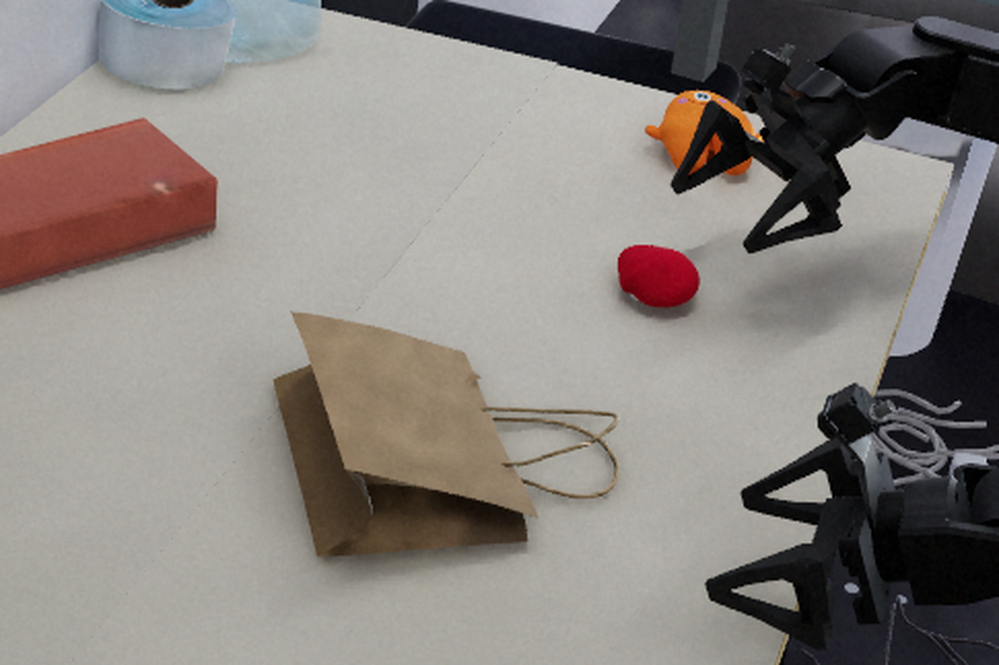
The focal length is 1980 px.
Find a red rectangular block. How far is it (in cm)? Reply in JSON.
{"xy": [3, 200], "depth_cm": 161.3}
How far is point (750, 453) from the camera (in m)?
1.47
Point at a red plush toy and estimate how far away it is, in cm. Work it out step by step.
Location: (672, 287)
Edge pixels: (618, 276), (700, 276)
Span in the image = 700 - 618 = 82 px
Real span ≈ 6.7 cm
Distance = focal length · real span / span in the image = 1980 · 6.7 / 82 = 161.8 cm
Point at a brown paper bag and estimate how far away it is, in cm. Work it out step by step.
Location: (377, 398)
Edge pixels: (286, 435), (616, 413)
Span in the image = √((616 - 286)² + (435 - 413)²) = 331 px
Real span ≈ 24.6 cm
Distance = focal length · real span / span in the image = 1980 · 24.6 / 331 = 147.2 cm
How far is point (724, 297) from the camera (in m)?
1.65
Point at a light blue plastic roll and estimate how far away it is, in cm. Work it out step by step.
Location: (145, 27)
Edge pixels: (98, 46), (321, 1)
Span in the image = √((321 - 98)² + (46 - 1)²) = 227 px
Real span ≈ 23.5 cm
Distance = focal length · real span / span in the image = 1980 · 23.5 / 227 = 205.0 cm
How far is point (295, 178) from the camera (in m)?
1.77
